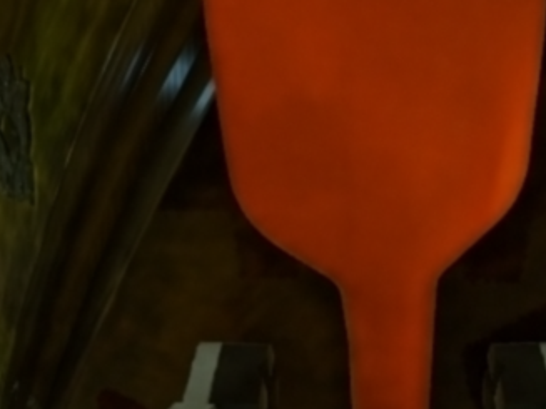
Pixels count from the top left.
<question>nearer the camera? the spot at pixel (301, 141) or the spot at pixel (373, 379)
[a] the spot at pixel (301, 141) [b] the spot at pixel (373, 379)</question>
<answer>a</answer>
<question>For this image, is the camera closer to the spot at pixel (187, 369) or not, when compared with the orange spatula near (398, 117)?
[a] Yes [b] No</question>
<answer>b</answer>
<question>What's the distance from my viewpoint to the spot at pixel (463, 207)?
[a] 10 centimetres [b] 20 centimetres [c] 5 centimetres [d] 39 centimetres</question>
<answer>a</answer>
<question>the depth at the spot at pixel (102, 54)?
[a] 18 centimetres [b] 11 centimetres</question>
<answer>b</answer>
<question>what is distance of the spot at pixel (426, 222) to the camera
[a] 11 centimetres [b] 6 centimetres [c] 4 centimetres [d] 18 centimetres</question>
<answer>a</answer>
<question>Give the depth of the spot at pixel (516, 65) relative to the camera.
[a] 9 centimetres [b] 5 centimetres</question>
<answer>a</answer>
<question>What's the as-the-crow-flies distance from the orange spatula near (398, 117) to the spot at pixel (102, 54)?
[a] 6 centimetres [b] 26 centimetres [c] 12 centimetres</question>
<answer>a</answer>
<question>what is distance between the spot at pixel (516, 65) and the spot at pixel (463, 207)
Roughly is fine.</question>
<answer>3 centimetres</answer>
